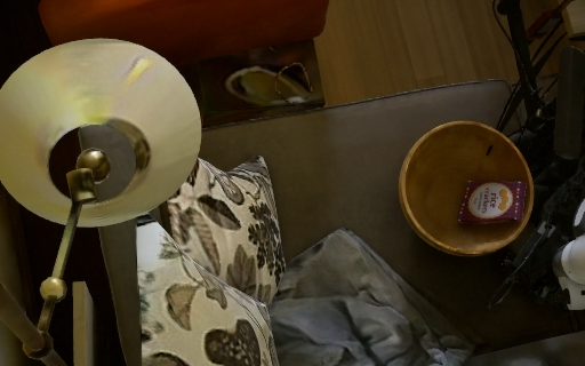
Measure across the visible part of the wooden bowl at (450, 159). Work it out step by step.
True size ~ 28.2 cm
Edges: (466, 121), (466, 255)
Size in pixels = 255 - 121 = 134 px
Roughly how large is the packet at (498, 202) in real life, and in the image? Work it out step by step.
True size ~ 13.5 cm
Edges: (461, 201), (524, 204)
Size in pixels = sqrt((524 - 461)**2 + (204 - 201)**2) = 63 px
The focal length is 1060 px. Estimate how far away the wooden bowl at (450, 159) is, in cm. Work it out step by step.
Depth = focal length * true size / size in pixels = 1060 * 28.2 / 134 = 223.1 cm
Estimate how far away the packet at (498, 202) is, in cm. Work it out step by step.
Depth = focal length * true size / size in pixels = 1060 * 13.5 / 63 = 227.1 cm
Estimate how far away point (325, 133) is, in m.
2.28
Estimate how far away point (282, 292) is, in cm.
212.9
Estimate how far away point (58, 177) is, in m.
2.65
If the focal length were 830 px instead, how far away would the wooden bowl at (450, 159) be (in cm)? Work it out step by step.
Depth = focal length * true size / size in pixels = 830 * 28.2 / 134 = 174.7 cm
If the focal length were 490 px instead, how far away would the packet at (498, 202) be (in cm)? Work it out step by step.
Depth = focal length * true size / size in pixels = 490 * 13.5 / 63 = 105.0 cm
